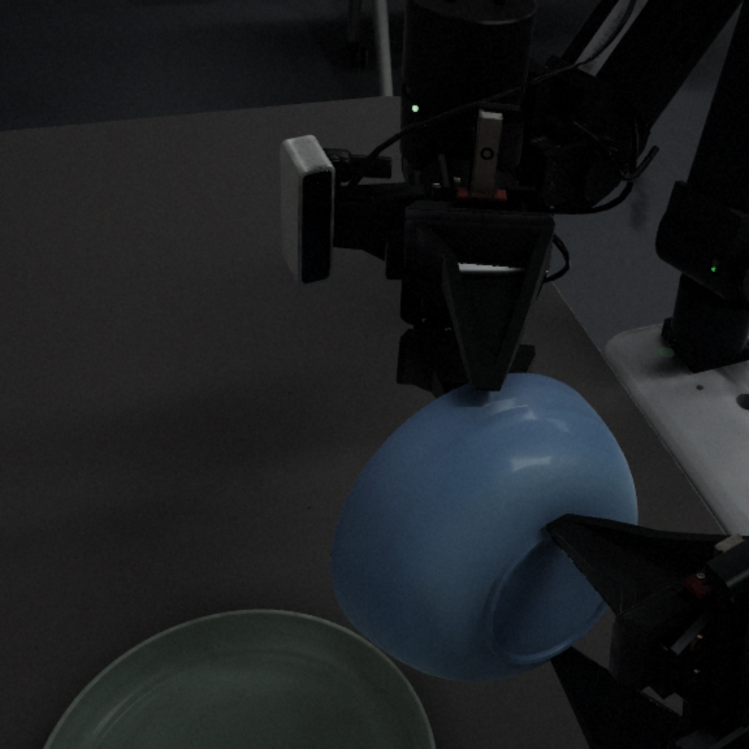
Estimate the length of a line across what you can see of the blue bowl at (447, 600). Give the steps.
Physical span ≈ 12.4 cm
Opposite edges: (377, 646), (603, 420)
Span in pixels = √((603 − 377)² + (646 − 420)²) = 320 px
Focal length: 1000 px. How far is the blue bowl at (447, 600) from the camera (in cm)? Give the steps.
Distance from the camera = focal length × physical span / span in pixels = 1000 × 12.4 / 320 = 38.8 cm
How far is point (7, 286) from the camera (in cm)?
82.6
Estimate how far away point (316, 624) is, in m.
0.565
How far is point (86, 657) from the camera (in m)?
0.570
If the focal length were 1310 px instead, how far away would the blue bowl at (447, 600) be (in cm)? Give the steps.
Distance from the camera = focal length × physical span / span in pixels = 1310 × 12.4 / 320 = 50.8 cm
